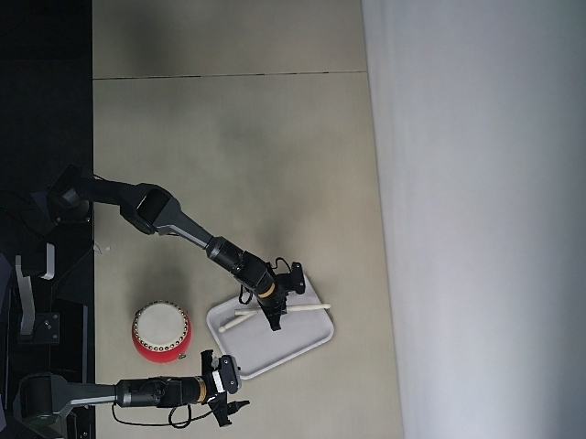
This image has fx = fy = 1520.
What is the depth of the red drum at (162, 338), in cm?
349.1
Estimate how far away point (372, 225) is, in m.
3.715
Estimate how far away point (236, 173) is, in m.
3.747
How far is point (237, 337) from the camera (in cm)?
357.2
